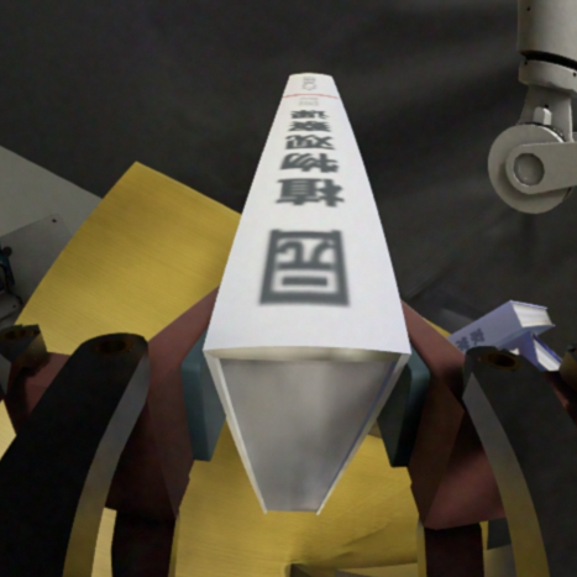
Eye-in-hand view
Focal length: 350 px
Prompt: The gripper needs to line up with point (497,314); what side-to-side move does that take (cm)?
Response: 21.9 cm right, roughly.

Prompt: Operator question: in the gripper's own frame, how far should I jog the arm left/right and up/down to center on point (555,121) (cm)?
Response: Go 20.5 cm right and 11.7 cm up.

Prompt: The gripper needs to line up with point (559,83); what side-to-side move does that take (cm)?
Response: 19.6 cm right, roughly.

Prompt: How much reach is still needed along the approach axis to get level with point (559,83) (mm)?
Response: Point (559,83): 114 mm.

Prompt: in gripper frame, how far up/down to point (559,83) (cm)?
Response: You'd move 14.4 cm up.

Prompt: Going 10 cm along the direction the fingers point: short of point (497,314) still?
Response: yes

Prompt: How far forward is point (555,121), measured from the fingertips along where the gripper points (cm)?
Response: About 13.4 cm, forward only.

